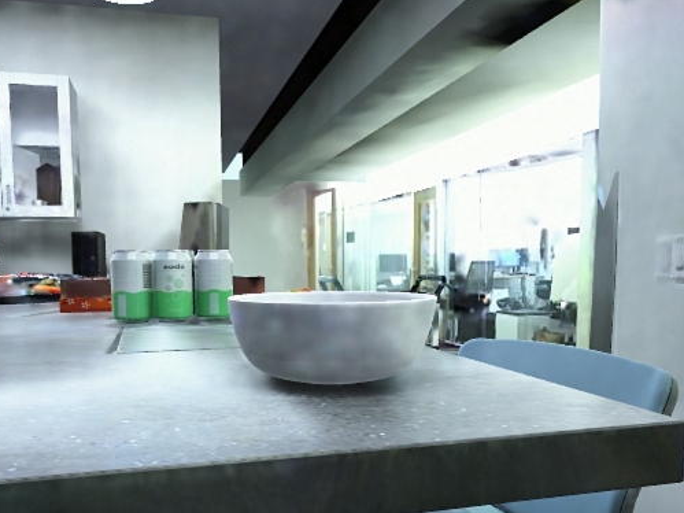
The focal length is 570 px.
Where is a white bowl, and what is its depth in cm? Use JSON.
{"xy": [289, 343], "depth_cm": 40.6}
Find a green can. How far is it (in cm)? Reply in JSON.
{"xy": [167, 299], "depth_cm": 94.3}
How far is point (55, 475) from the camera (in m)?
0.260
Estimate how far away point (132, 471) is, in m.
0.267
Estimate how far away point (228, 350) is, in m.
0.638
